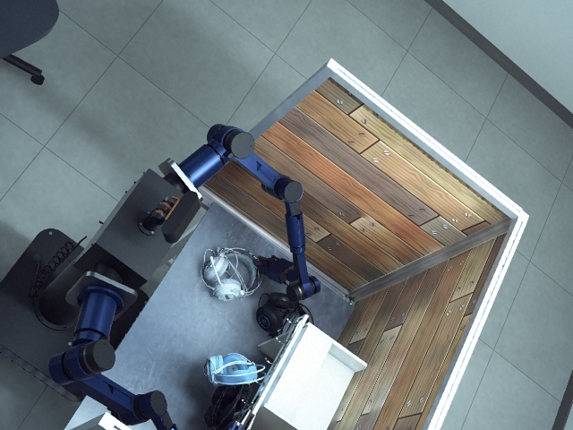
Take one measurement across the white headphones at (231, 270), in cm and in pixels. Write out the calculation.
True size ≈ 19.5 cm
Endpoints: (231, 248), (231, 300)
Size in the image = 300 − 248 = 52 px
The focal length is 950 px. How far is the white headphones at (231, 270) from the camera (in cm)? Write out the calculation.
Distance from the camera = focal length × true size ÷ size in the image = 950 × 19.5 ÷ 52 = 356.2 cm
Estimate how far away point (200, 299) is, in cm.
341.1
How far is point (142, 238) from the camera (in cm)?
268.2
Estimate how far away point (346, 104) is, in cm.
281.8
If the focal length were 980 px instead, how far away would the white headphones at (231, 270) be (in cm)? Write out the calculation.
Distance from the camera = focal length × true size ÷ size in the image = 980 × 19.5 ÷ 52 = 367.5 cm
